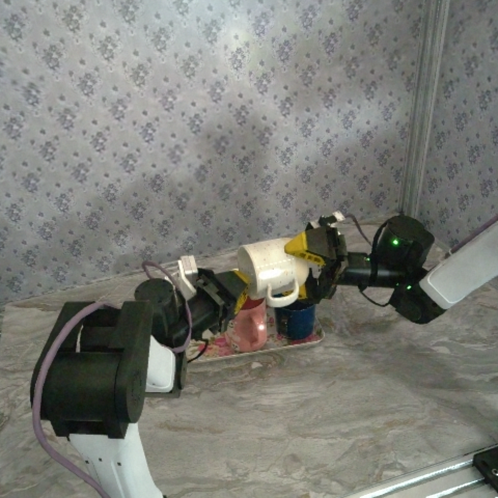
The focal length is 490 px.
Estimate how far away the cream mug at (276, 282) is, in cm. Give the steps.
True size: about 11.0 cm
Endpoints: (268, 240), (281, 306)
Size in the image = sqrt((281 - 268)^2 + (306 - 240)^2) = 67 px
Depth = focal length * true size / size in the image = 490 * 11.0 / 67 = 80.4 cm
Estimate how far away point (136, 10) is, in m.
1.001
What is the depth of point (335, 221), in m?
0.828
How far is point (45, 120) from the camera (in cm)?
106.1
